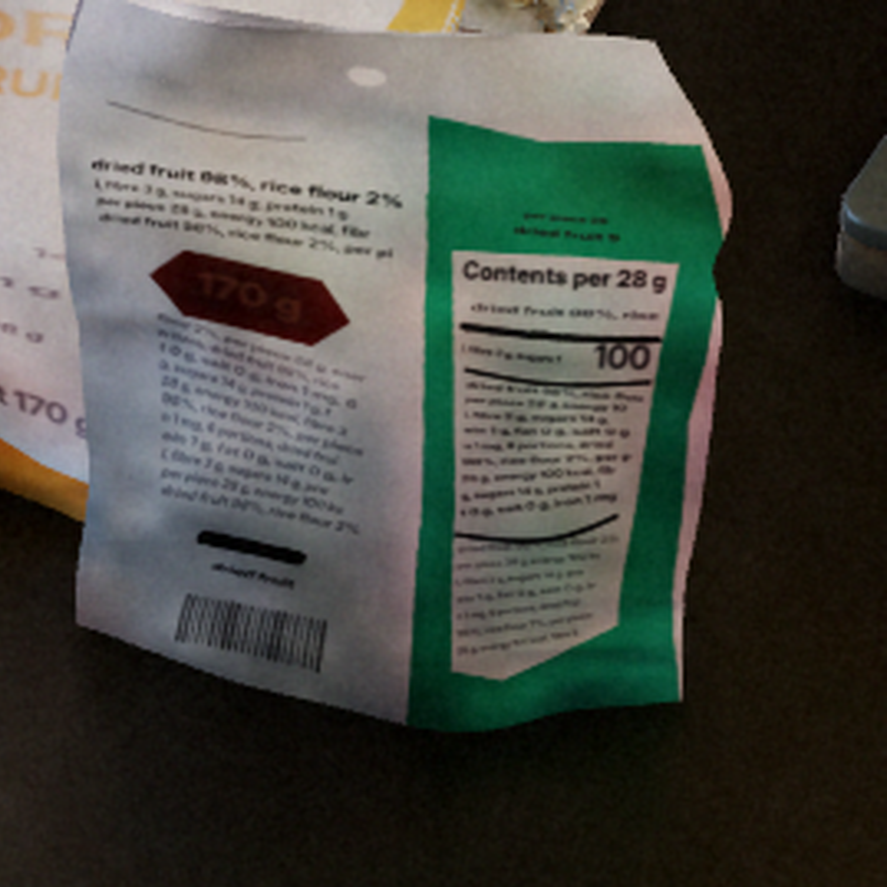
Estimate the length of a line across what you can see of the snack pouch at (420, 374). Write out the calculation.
True size ~ 14.3 cm
Edge pixels: (79, 347), (715, 398)
Apparent size = sqrt((715 - 79)**2 + (398 - 347)**2) = 638 px
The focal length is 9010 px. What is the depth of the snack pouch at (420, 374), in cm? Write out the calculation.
Depth = focal length * true size / apparent size = 9010 * 14.3 / 638 = 201.9 cm
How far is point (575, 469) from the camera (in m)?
2.015
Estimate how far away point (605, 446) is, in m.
2.010
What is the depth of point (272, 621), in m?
2.076
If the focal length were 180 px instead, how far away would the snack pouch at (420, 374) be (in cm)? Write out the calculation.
Depth = focal length * true size / apparent size = 180 * 14.3 / 638 = 4.0 cm
